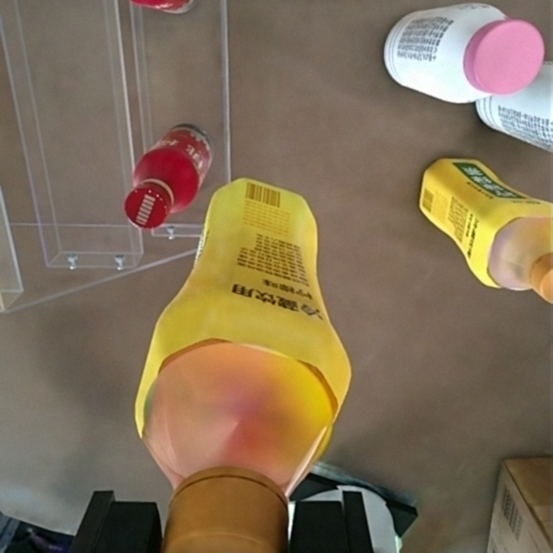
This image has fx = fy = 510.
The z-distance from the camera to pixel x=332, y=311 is 22 inches.
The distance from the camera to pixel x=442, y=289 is 22 inches.
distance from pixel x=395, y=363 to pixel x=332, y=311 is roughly 4 inches
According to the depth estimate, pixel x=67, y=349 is 23 inches from the camera.
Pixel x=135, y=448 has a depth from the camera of 26 inches.
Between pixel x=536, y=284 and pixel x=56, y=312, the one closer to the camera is pixel x=536, y=284.
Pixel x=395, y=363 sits 24 inches from the camera.
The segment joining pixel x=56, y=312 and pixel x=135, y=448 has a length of 8 inches.
